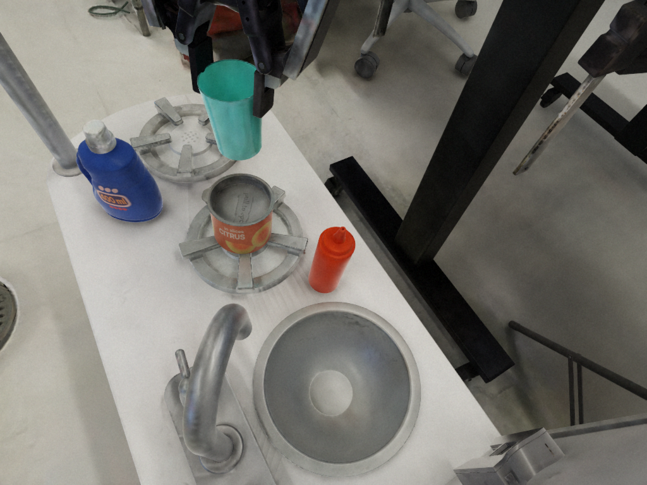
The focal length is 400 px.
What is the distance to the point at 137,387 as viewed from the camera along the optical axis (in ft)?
1.236

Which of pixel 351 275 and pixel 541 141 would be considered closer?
pixel 541 141

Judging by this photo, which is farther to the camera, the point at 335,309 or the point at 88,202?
the point at 88,202

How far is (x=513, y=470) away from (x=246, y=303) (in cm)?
28.0

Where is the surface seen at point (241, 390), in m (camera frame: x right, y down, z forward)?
(-0.078, 0.142, 0.384)

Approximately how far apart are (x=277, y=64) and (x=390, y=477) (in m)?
0.353

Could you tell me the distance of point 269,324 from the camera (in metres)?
0.419

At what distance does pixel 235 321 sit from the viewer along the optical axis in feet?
0.856

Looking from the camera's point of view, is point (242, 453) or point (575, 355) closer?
point (242, 453)

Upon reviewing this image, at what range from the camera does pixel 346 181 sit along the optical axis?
0.986m

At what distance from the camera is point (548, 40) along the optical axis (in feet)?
1.415

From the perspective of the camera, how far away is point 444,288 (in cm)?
86.1

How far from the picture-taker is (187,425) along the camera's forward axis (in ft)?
0.763

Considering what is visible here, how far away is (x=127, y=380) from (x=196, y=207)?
205mm

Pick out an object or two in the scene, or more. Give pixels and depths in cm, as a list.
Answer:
- red ketchup bottle [328,276]: 40.2 cm
- gray sink bowl [311,389]: 44.8 cm
- blue detergent bottle [127,194]: 41.8 cm
- tap spout [222,343]: 24.3 cm
- teal cup [222,105]: 29.1 cm

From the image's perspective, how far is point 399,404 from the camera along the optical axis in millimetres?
407

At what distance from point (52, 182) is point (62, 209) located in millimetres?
45

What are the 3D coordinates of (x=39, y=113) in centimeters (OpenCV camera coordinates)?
(-29.6, -13.4, 41.9)
